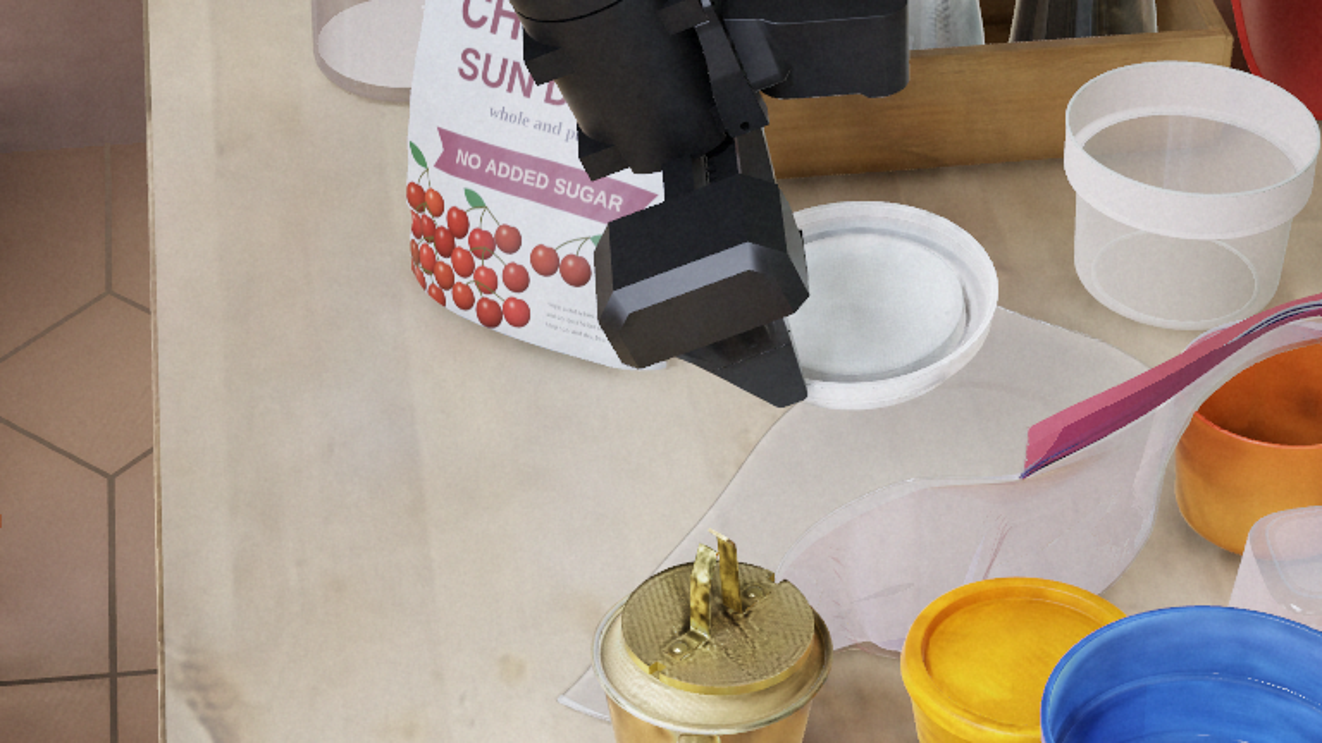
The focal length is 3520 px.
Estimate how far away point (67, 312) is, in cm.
287.7
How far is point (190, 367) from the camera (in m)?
1.287
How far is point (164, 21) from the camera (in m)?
1.488
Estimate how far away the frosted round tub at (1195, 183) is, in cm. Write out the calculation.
Actual size ≈ 8.5 cm
Edge pixels: (1076, 196), (1309, 196)
Size in pixels = 1309 - 1076 = 233 px
Distance = focal length * actual size / size in pixels = 3520 * 8.5 / 233 = 128.4 cm
